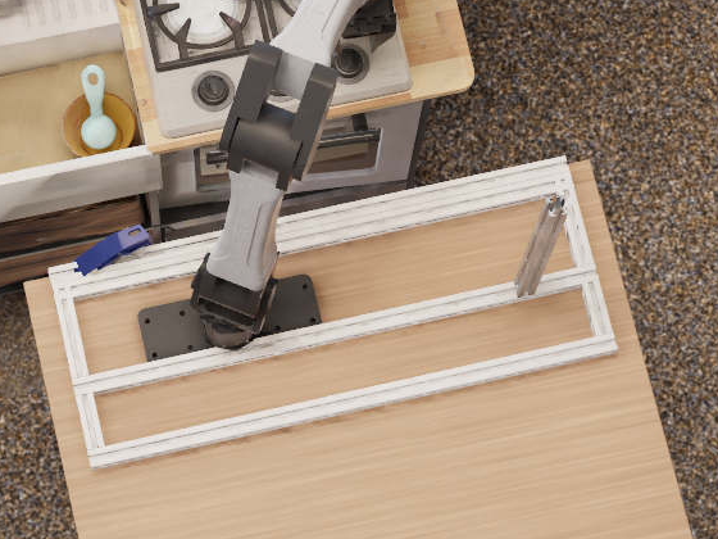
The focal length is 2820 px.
Input: Let me know the depth of the surface at (227,1).
Output: Approximately 3.24 m
Input: Work out how far the surface at (105,385) is from the camera's viewpoint.
Output: Approximately 3.11 m
Input: Camera-to-surface at (354,5) range?
Output: Approximately 2.89 m
Input: For this image, determine the depth of the surface at (639,498).
Output: Approximately 3.12 m
Input: Distance of the surface at (498,71) from the lens?
Output: Approximately 3.81 m
Input: Work out how far the surface at (696,0) is from the camera's viewpoint.
Output: Approximately 3.85 m
Input: Estimate the distance from the camera to the surface at (644,293).
Output: Approximately 3.74 m
Input: What's the as-the-crow-flies distance from the surface at (227,1) to the surface at (644,293)?
Output: Approximately 0.80 m
